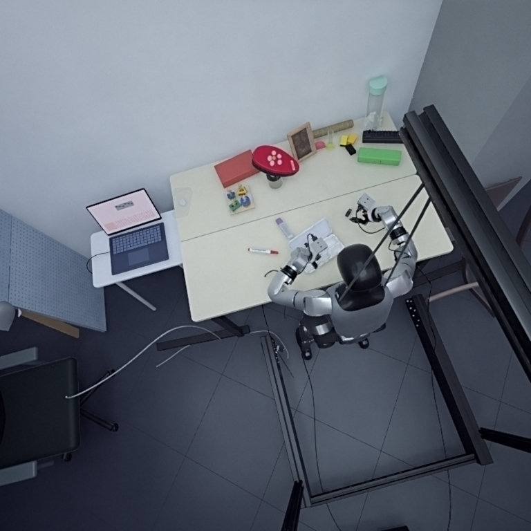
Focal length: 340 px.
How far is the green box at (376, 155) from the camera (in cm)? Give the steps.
Real size ≈ 18.9 cm
Endpoints: (358, 154), (400, 158)
Size in pixels = √((400 - 358)² + (158 - 154)²) = 42 px
Distance from the camera = focal length · real size / size in pixels = 340 · 18.9 / 42 = 153.0 cm
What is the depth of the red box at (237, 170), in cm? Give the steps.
Real size ≈ 12.4 cm
Endpoints: (232, 157), (242, 180)
Size in pixels = √((242 - 232)² + (180 - 157)²) = 25 px
Distance from the camera = focal length · real size / size in pixels = 340 · 12.4 / 25 = 168.6 cm
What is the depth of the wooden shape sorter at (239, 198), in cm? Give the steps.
Real size ≈ 12.0 cm
Endpoints: (226, 202), (250, 195)
Size in pixels = √((250 - 226)² + (202 - 195)²) = 25 px
Distance from the camera = focal length · real size / size in pixels = 340 · 12.0 / 25 = 163.2 cm
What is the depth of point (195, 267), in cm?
157.7
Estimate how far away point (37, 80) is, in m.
1.18
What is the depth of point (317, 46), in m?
1.31
